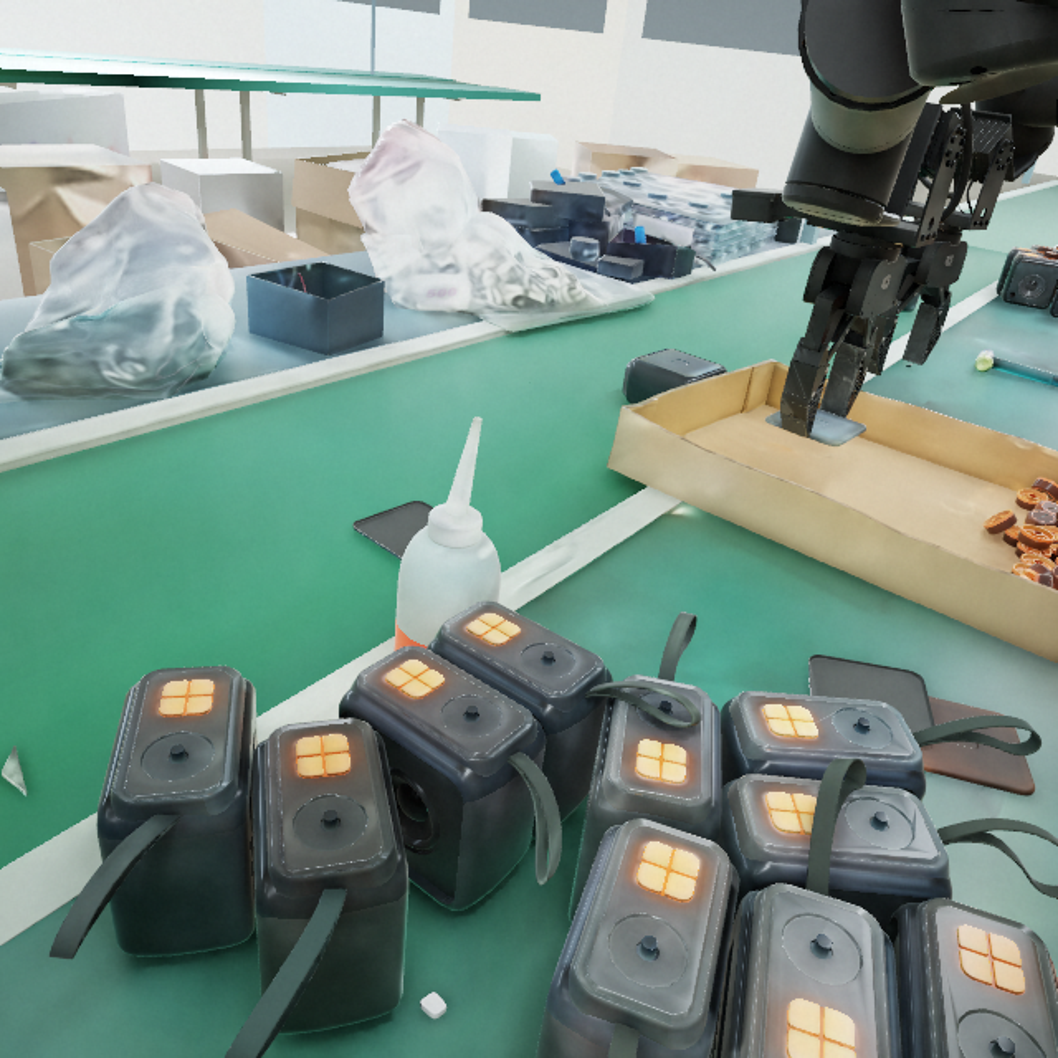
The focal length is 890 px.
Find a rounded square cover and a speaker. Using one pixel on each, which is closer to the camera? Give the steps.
Rounded square cover: at (840, 433), depth ≈ 80.4 cm
Speaker: at (202, 881), depth ≈ 34.6 cm
Comparison: 34.6 < 80.4
Closer to the camera: speaker
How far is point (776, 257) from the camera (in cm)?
188.5
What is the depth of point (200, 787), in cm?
33.4
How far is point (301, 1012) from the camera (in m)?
0.333
